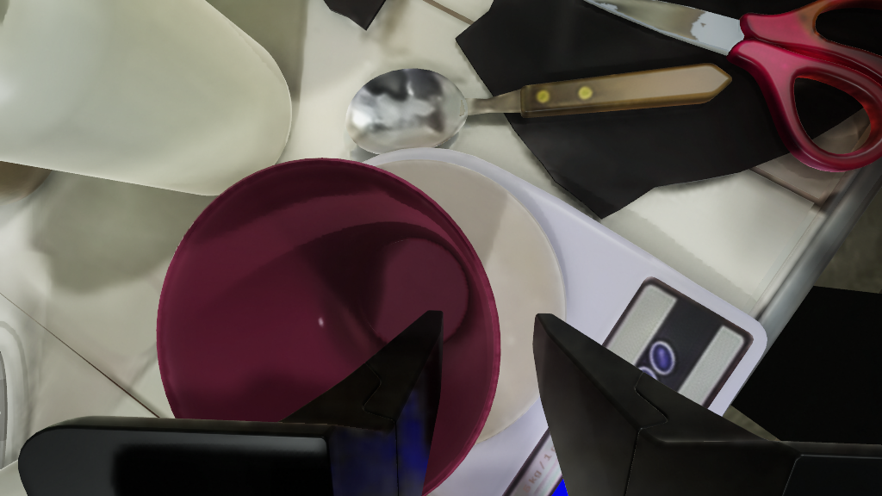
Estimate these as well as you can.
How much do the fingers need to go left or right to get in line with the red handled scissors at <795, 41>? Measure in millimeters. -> 145 to the right
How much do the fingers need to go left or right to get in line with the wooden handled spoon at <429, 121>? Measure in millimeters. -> 25 to the left
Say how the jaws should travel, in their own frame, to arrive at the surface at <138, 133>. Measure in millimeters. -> 129 to the left; 44 up; 63 forward
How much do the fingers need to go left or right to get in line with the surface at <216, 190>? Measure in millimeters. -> 142 to the left
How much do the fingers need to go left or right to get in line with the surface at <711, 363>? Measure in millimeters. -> 110 to the right
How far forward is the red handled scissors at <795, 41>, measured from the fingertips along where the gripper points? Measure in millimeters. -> 125
